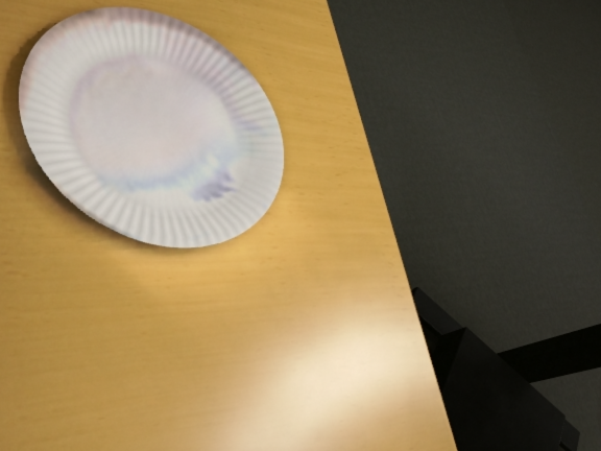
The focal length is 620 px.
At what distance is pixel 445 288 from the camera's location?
67.48 inches

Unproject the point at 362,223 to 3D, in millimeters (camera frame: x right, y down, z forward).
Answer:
(60, -2, 605)

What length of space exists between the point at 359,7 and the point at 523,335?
114.2 centimetres

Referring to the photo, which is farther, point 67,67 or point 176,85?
point 176,85

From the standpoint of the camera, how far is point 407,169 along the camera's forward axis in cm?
182.9

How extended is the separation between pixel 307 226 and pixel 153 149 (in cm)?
15.4

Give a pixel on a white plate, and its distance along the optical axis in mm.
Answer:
(153, 133), 518 mm

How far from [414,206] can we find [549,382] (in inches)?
24.81

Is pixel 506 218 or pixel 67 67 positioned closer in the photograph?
pixel 67 67

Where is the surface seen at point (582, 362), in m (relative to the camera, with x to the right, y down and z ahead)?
(0.643, 0.313, 1.433)

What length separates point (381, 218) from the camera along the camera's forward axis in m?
0.621

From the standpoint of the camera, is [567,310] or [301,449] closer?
[301,449]

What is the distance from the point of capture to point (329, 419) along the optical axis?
500mm

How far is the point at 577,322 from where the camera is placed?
6.439 ft

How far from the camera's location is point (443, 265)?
5.735ft

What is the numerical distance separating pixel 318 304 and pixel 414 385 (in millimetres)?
117

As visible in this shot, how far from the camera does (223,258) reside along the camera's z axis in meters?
0.508

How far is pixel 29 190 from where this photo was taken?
44.4 centimetres
